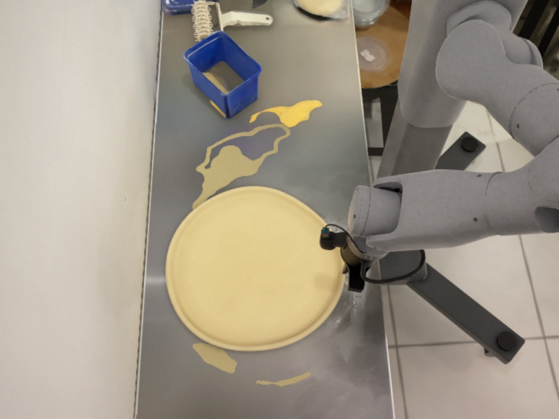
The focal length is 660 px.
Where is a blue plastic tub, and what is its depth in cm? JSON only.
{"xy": [208, 48], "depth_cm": 140.3}
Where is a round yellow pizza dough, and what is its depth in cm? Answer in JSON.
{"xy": [242, 276], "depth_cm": 125.7}
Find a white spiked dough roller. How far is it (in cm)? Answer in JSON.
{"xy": [231, 19], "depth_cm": 150.4}
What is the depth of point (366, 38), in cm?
207.3
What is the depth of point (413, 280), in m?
2.001
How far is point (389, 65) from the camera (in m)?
2.027
